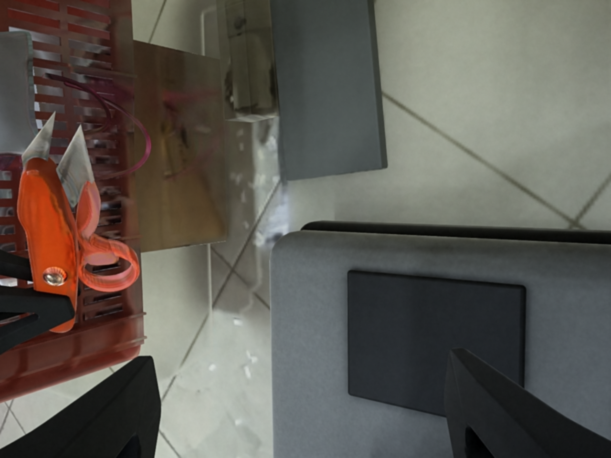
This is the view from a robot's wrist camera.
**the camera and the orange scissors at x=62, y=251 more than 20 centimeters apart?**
yes

